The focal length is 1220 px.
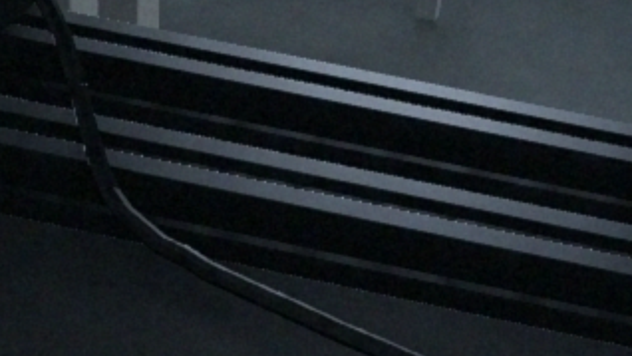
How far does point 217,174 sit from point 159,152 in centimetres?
2.6

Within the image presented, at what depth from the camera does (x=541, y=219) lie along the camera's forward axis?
0.40 m

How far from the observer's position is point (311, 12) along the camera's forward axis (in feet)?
7.54

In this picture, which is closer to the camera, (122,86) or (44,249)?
(44,249)

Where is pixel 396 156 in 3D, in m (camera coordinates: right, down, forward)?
(0.031, -0.008, 0.467)

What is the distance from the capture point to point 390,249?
39.8 centimetres

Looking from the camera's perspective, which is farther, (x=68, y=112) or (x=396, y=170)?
(x=396, y=170)

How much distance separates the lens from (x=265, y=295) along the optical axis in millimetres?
366

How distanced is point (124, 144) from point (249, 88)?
0.06 metres

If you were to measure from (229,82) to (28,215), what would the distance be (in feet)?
0.29

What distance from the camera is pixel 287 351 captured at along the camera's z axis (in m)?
0.37

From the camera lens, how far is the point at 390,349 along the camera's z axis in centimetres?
34.9

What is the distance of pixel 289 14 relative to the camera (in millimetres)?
2283

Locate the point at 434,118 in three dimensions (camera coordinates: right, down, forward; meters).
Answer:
(0.044, -0.022, 0.454)

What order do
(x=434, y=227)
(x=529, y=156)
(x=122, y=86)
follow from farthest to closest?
1. (x=122, y=86)
2. (x=529, y=156)
3. (x=434, y=227)

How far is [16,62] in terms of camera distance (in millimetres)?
491

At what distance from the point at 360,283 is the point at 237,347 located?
0.177 ft

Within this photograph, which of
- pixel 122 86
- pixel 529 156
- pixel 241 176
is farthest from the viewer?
pixel 122 86

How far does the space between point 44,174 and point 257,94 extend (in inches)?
3.49

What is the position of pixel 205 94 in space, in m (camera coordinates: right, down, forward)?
(-0.042, -0.032, 0.471)

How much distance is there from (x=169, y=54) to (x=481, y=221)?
15.3 cm

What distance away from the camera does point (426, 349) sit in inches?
14.94

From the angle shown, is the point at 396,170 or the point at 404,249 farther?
the point at 396,170
